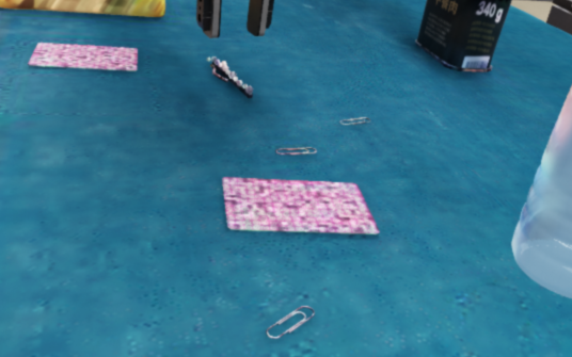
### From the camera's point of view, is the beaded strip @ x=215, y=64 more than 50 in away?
No

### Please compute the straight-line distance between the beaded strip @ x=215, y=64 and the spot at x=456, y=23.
Measured in 3D, the distance from the beaded strip @ x=215, y=64 to the spot at x=456, y=23 is 9.9 in.

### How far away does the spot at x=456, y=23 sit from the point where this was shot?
The distance from the camera to the spot at x=456, y=23 is 25.4 in.

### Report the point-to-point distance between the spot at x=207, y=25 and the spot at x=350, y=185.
The distance of the spot at x=207, y=25 from the spot at x=350, y=185 is about 7.4 in.

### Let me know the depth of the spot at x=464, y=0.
The spot at x=464, y=0 is at a depth of 24.9 in.

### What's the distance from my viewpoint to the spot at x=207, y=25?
The spot at x=207, y=25 has a depth from the camera of 19.9 in.

